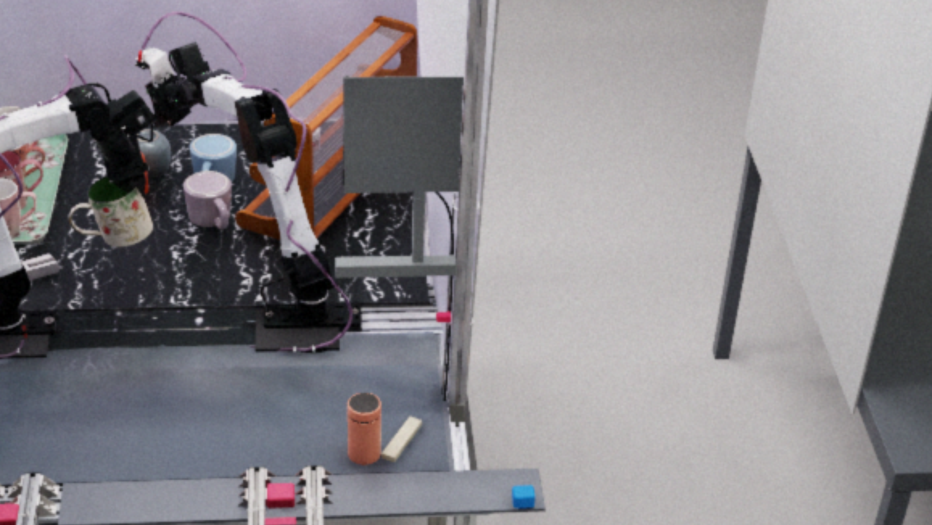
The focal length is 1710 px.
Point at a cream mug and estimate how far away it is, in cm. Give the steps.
Position in the image: (126, 211)
Opposite edges: (90, 202), (152, 226)
Span in pixels = sqrt((152 - 90)**2 + (226 - 202)**2) = 66 px
Physical span ~ 13.6 cm
Distance = focal length * physical span / span in pixels = 1710 * 13.6 / 66 = 352.4 cm
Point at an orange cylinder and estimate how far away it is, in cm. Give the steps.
Position in the image: (367, 424)
Opposite edges: (364, 392), (364, 465)
Span in pixels = 465 - 392 = 73 px
Physical span ~ 14.1 cm
Distance = focal length * physical span / span in pixels = 1710 * 14.1 / 73 = 330.3 cm
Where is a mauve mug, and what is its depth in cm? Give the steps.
Position in the image: (208, 195)
Opposite edges: (207, 170), (207, 227)
Span in pixels = 227 - 170 = 57 px
Physical span ~ 12.5 cm
Distance = focal length * physical span / span in pixels = 1710 * 12.5 / 57 = 375.0 cm
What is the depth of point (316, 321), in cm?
347.0
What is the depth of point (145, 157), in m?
3.82
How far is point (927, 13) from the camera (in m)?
3.01
